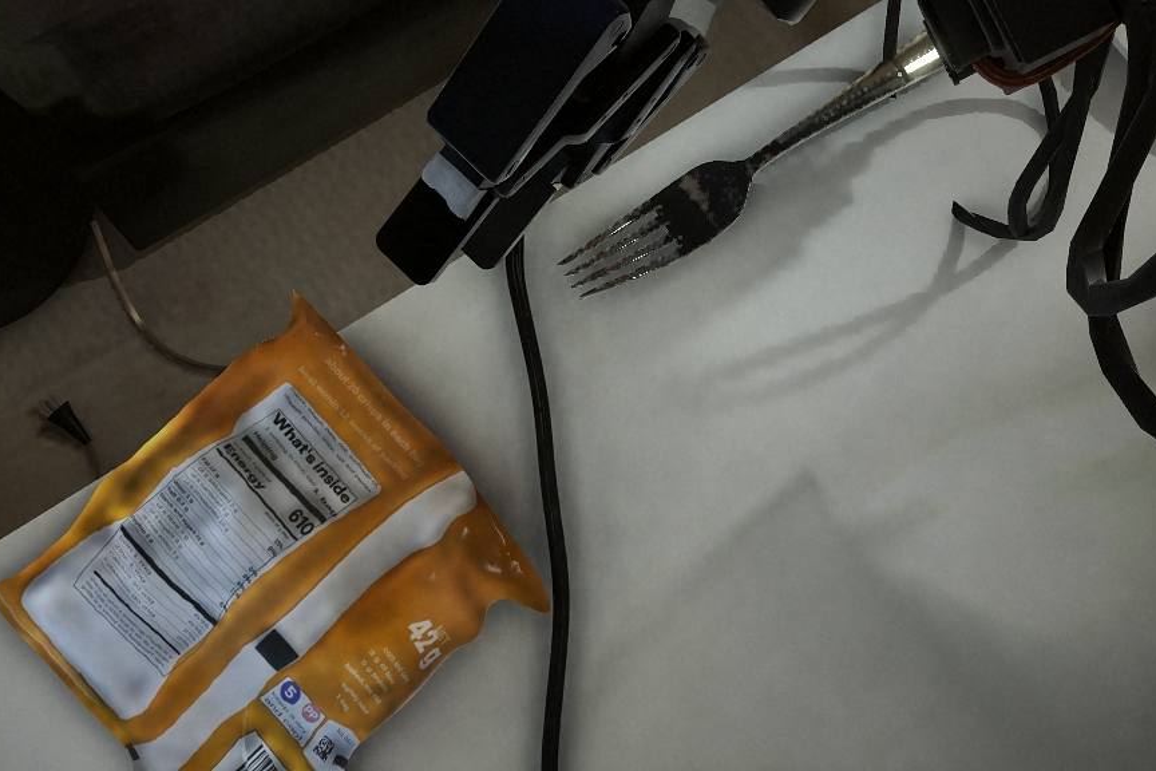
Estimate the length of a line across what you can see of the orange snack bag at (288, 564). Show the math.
True size ~ 14.8 cm
Endpoints: (103, 722), (437, 438)
Size in the image = sqrt((437 - 103)**2 + (722 - 438)**2) = 438 px
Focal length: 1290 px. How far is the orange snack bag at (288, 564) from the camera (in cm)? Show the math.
Depth = focal length * true size / size in the image = 1290 * 14.8 / 438 = 43.6 cm
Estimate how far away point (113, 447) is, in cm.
120.9
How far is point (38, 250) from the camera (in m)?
1.212
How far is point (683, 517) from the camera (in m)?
0.460
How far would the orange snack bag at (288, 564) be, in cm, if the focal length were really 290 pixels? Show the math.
Depth = focal length * true size / size in the image = 290 * 14.8 / 438 = 9.8 cm
